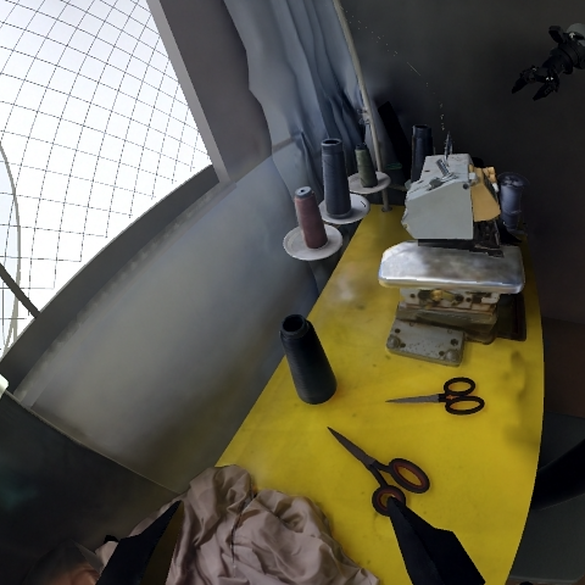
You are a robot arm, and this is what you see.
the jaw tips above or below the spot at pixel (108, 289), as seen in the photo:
below
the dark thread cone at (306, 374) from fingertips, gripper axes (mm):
right by 41, down by 56, forward by 318
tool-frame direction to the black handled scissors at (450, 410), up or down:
down
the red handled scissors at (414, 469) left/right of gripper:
right
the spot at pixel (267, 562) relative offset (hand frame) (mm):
left by 15, down by 256, forward by 137
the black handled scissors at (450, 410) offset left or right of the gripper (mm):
right by 268
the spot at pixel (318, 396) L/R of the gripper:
right
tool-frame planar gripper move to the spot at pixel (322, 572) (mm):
right by 52, down by 261
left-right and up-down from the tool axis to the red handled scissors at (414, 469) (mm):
right by 193, down by 178
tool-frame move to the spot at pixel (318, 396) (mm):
right by 66, down by 106, forward by 349
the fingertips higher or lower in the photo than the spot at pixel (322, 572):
higher
